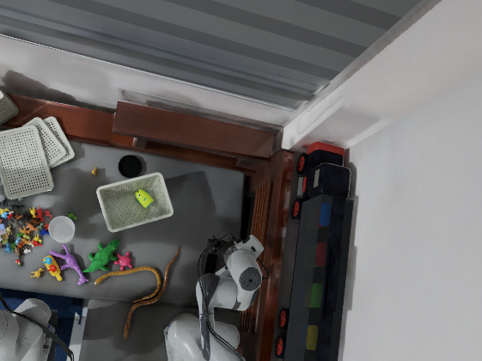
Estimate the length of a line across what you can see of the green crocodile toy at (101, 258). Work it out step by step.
True span ≈ 16.3 cm
Edges: (90, 271), (118, 240)
Span in pixels = √((118 - 90)² + (271 - 240)²) = 42 px
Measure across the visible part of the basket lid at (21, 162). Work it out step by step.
True span ≈ 26.2 cm
Edges: (11, 129), (31, 194)
Span in pixels = √((31 - 11)² + (194 - 129)²) = 68 px
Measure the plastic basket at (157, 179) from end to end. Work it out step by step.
True span ≈ 26.2 cm
Edges: (102, 210), (167, 192)
Span in pixels = √((167 - 102)² + (210 - 192)²) = 67 px
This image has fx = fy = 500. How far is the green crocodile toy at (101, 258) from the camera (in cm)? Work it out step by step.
Distance from the camera = focal length · true span / span in pixels = 500 · 16.3 / 42 = 194.0 cm
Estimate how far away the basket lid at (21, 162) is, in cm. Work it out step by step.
Distance from the camera = focal length · true span / span in pixels = 500 · 26.2 / 68 = 192.6 cm
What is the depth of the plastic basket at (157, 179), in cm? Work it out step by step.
Distance from the camera = focal length · true span / span in pixels = 500 · 26.2 / 67 = 195.5 cm
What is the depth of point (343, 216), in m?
1.69
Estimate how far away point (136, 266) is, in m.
2.05
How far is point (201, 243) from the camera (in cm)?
214.0
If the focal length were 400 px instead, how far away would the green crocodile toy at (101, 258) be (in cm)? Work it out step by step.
Distance from the camera = focal length · true span / span in pixels = 400 · 16.3 / 42 = 155.2 cm
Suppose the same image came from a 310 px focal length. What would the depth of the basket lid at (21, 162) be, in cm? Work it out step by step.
Distance from the camera = focal length · true span / span in pixels = 310 · 26.2 / 68 = 119.4 cm
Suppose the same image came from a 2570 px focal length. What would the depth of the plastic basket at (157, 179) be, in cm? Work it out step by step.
Distance from the camera = focal length · true span / span in pixels = 2570 · 26.2 / 67 = 1005.0 cm
